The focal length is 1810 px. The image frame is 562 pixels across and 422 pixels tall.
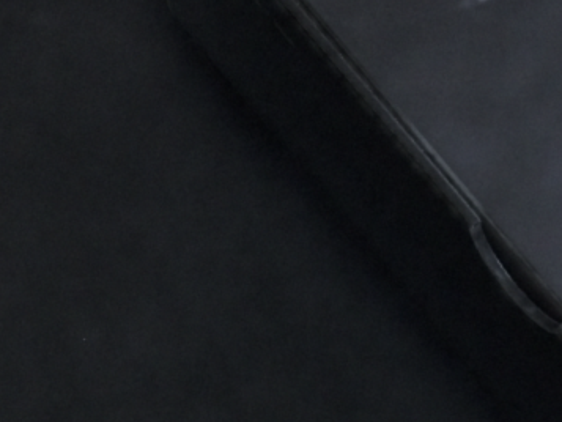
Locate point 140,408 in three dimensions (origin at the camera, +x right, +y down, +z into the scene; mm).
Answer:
(-26, 37, 336)

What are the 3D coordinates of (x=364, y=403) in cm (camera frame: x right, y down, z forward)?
(1.5, 3.6, 33.4)

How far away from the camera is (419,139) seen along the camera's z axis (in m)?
0.269

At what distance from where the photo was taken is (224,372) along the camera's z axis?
33.7 centimetres

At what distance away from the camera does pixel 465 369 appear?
33.5 centimetres

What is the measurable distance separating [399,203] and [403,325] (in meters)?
0.048

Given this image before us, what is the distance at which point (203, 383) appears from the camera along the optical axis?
33.7cm

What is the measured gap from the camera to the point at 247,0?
0.973 feet

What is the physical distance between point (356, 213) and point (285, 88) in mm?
30

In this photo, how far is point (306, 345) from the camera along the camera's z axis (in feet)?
1.109

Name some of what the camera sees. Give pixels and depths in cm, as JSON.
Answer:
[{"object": "black box", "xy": [439, 248], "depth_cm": 29.0}]

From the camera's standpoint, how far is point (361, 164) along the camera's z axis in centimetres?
30.1

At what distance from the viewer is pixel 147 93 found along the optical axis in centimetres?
35.6
